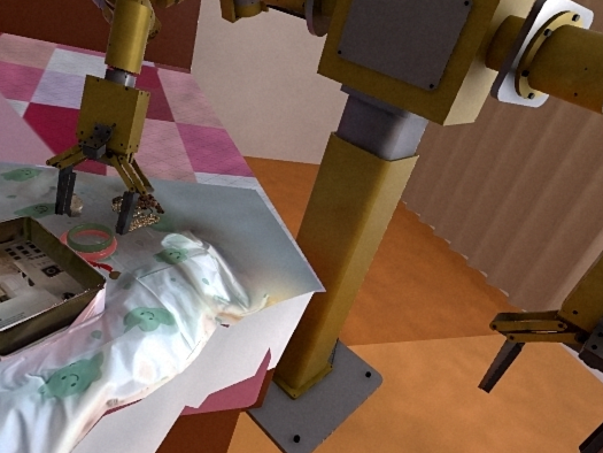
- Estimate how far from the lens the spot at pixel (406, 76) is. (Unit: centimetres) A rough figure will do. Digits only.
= 81
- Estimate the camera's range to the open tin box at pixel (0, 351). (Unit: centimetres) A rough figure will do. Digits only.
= 46
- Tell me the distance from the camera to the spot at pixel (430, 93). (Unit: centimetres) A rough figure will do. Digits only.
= 79
